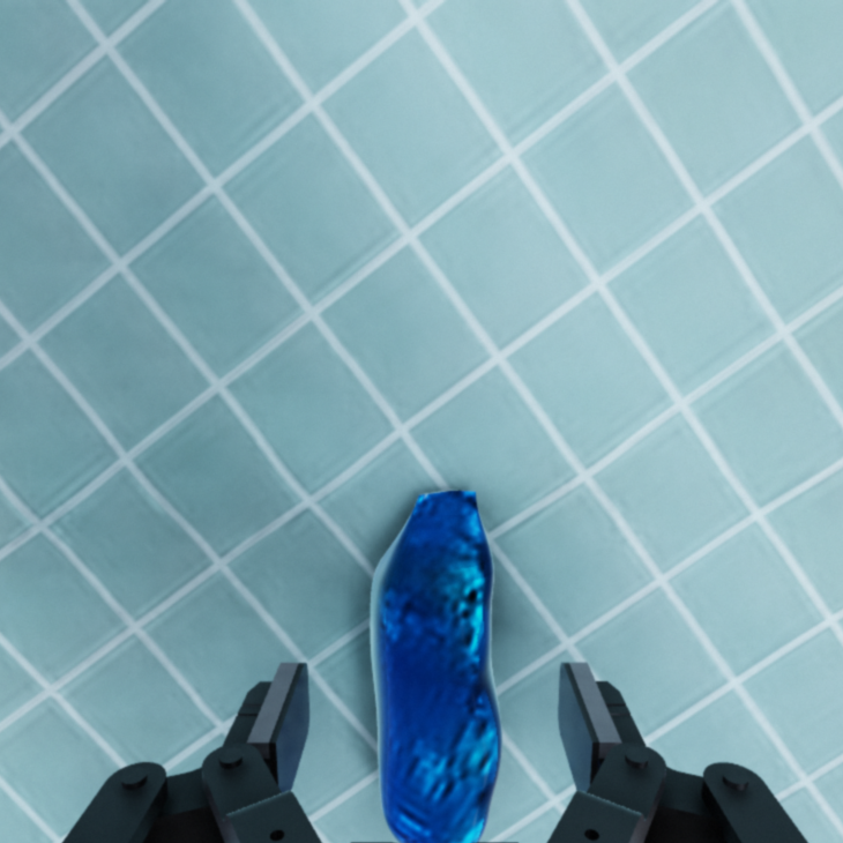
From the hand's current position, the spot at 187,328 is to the left.
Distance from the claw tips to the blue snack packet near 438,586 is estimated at 2.9 centimetres.
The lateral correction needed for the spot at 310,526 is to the left.
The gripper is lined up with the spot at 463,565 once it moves 0.9 centimetres right and 3.1 centimetres up.
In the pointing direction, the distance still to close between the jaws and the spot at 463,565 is 1.6 centimetres.
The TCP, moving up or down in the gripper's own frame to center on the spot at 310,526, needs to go 3.3 centimetres up.
